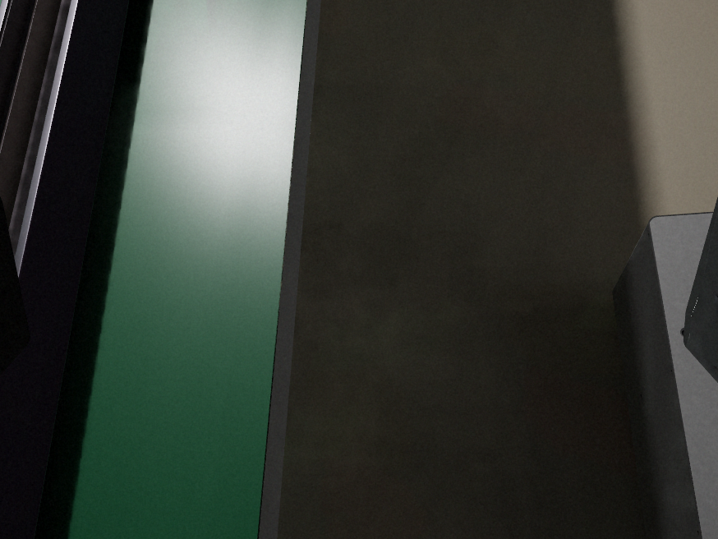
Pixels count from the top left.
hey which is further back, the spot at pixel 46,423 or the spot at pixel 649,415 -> The spot at pixel 649,415.
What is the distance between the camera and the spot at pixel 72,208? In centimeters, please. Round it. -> Roughly 35 cm.
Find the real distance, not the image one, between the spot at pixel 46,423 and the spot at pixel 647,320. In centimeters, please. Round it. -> Roughly 72 cm.
